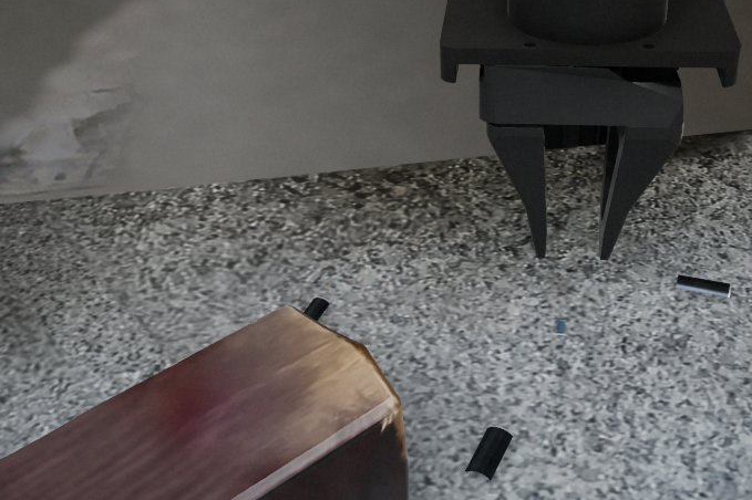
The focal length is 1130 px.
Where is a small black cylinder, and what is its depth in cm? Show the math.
Location: (712, 288)
Endpoints: (676, 281), (730, 290)
Size in the image = √((730 - 676)² + (290 - 281)²) = 55 px
True size ≈ 2.4 cm
Distance from the camera = focal length × true size / size in the image = 1130 × 2.4 / 55 = 49.3 cm
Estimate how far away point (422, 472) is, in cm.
43.8
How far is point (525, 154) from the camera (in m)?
0.40
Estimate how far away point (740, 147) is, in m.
0.60
